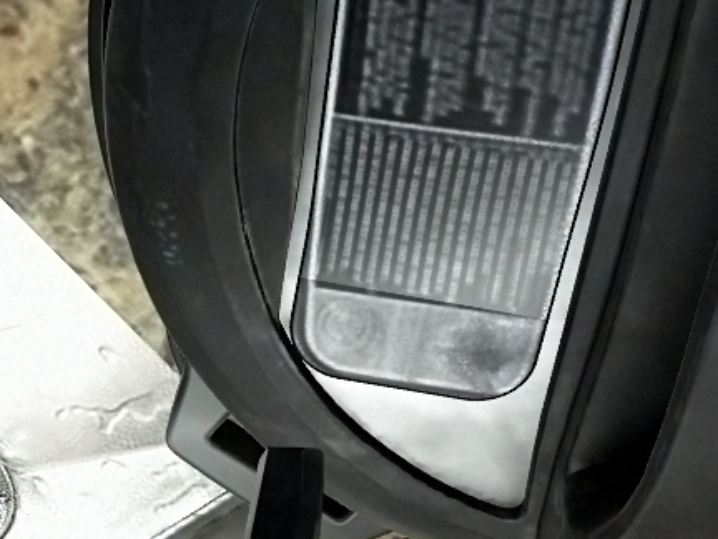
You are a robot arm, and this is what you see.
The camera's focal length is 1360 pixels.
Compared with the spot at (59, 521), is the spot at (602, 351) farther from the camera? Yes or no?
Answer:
No
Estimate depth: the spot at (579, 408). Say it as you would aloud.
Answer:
Two hundred fifty-nine millimetres
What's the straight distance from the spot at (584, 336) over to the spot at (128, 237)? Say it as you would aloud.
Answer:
Eighty-nine millimetres
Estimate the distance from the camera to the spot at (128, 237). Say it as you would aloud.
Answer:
Two hundred sixty-four millimetres
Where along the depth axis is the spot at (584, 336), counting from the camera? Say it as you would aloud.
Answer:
Two hundred fifty-four millimetres
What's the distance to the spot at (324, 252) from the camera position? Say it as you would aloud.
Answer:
Two hundred fifty-three millimetres
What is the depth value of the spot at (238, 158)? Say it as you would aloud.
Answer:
Two hundred forty-three millimetres
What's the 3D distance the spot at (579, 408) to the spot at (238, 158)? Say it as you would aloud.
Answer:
Seventy-nine millimetres
